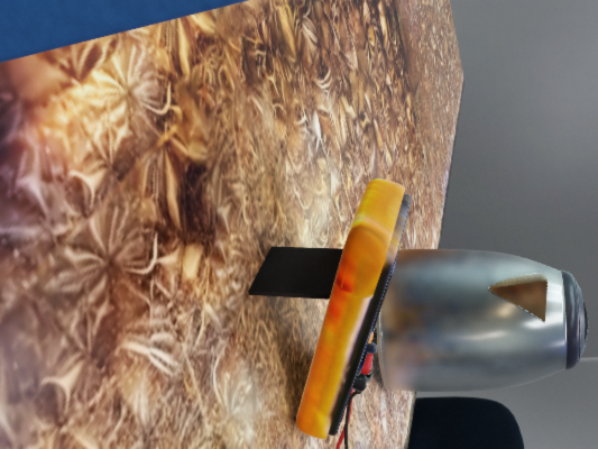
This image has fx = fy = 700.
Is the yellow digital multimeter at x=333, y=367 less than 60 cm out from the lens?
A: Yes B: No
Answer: A: Yes
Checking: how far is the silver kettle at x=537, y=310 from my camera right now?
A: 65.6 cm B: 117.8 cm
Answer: A: 65.6 cm
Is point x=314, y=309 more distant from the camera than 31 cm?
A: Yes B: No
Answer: A: Yes
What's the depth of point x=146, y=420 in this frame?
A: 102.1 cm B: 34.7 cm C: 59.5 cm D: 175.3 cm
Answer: B: 34.7 cm
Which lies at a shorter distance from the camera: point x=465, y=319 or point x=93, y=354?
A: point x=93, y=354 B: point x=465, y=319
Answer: A: point x=93, y=354
